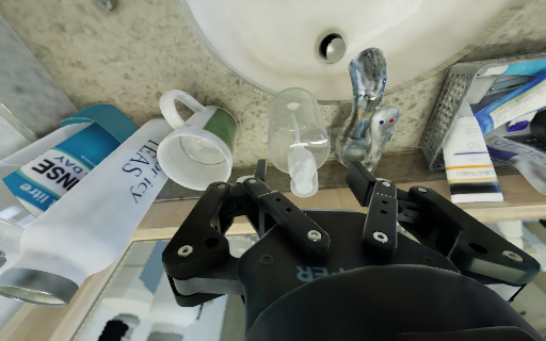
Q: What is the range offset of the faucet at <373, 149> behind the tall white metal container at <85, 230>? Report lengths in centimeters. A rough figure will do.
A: 5 cm
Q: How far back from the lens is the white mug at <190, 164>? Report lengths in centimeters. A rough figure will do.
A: 29 cm
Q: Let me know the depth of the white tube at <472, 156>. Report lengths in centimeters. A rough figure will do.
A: 25 cm
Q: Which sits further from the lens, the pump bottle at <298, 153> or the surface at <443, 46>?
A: the surface at <443, 46>
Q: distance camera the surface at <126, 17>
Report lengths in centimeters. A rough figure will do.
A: 24 cm
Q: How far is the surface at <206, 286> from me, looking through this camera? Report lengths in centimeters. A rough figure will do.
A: 7 cm
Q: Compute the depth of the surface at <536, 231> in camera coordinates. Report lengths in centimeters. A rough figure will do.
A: 23 cm
